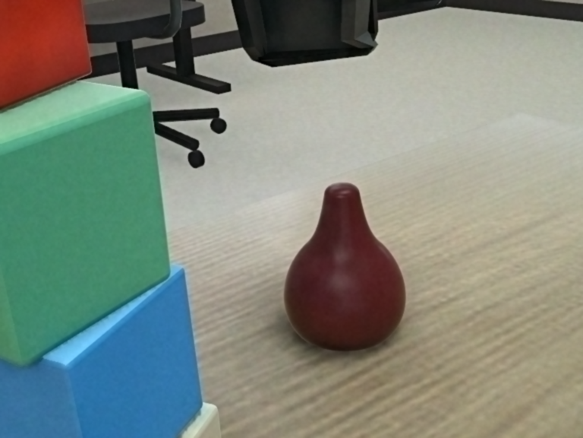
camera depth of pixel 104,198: 10.0 cm.
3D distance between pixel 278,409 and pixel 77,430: 8.1 cm.
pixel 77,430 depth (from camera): 10.0 cm.
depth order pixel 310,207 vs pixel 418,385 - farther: Pixel 310,207.
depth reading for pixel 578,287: 21.9 cm.
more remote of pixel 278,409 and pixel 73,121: Pixel 278,409.
